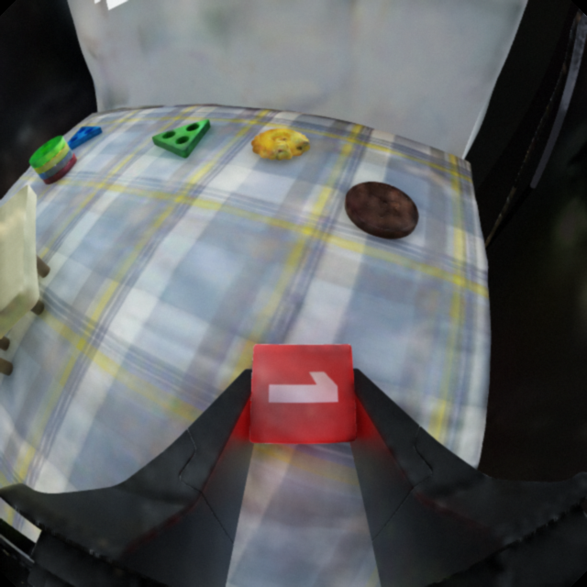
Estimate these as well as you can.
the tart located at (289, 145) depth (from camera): 182 millimetres.
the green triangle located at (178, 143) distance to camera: 195 millimetres.
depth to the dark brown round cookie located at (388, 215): 149 millimetres.
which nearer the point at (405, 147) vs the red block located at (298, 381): The red block located at (298, 381).
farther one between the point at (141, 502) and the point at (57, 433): The point at (57, 433).
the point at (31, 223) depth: 106 millimetres.
